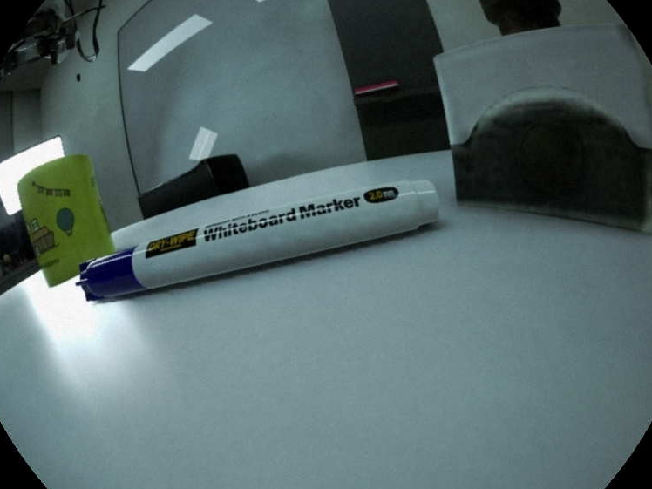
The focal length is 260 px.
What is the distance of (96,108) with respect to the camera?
99.9 cm

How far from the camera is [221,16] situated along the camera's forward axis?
2.197 feet

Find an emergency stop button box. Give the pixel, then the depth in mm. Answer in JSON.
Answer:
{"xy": [556, 133], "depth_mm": 46}

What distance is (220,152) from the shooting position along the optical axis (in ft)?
2.936

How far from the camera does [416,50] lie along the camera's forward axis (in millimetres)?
598

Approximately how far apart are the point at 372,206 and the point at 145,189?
141.2 cm

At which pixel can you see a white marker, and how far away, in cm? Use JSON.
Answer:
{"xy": [242, 247], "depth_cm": 6.4}

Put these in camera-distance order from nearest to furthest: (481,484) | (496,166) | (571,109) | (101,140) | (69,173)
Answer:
(481,484), (571,109), (496,166), (69,173), (101,140)

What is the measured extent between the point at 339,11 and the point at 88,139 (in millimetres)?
1748

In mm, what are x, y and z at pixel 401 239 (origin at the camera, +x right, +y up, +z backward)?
(21, 1, -68)

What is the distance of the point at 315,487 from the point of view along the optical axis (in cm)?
1.6

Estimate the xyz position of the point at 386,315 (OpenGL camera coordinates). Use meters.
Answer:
(0.010, -0.011, -0.039)

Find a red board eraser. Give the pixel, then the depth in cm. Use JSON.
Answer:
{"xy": [394, 85], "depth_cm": 61.8}

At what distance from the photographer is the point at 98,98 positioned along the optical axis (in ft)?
3.184

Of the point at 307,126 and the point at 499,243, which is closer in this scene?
the point at 499,243

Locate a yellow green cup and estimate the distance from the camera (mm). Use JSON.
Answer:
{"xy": [64, 182], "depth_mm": 121}

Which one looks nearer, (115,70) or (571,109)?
(571,109)

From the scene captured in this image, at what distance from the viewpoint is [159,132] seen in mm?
932

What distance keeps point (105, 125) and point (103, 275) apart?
1.740 meters

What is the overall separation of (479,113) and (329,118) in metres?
0.781

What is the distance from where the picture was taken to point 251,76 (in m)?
0.753
